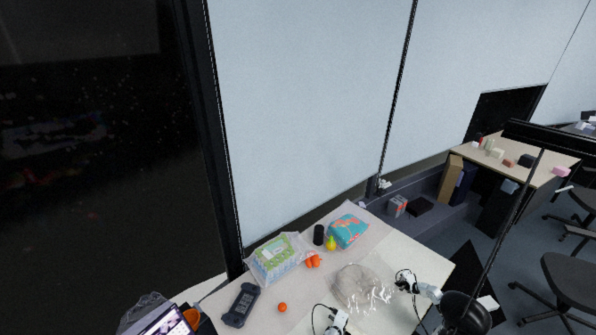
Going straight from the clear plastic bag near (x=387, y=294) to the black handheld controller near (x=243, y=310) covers 73 cm.
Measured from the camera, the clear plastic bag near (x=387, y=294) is 129 cm away.
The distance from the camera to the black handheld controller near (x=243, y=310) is 122 cm.
